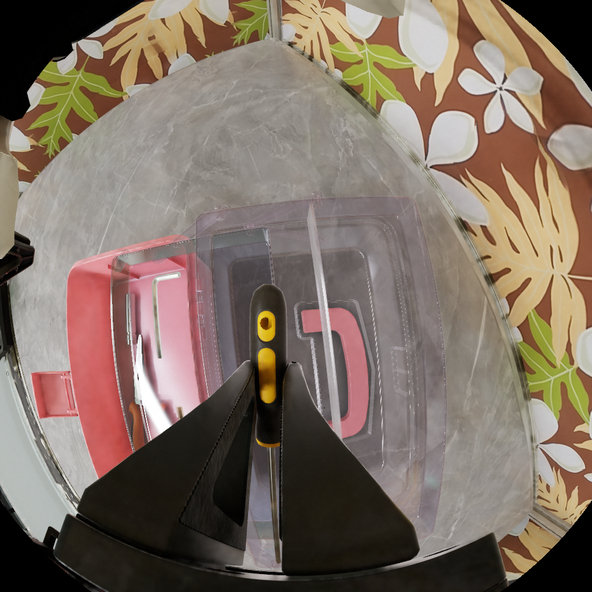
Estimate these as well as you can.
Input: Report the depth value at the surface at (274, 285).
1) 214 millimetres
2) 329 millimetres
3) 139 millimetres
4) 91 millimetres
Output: 4)
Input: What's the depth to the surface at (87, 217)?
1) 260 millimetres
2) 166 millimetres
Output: 1)
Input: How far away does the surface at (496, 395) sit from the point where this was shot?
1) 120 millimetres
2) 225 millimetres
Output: 2)
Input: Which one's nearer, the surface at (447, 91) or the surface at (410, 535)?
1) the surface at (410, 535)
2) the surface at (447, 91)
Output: 1)
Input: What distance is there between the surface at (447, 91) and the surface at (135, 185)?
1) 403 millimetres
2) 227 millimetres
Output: 1)
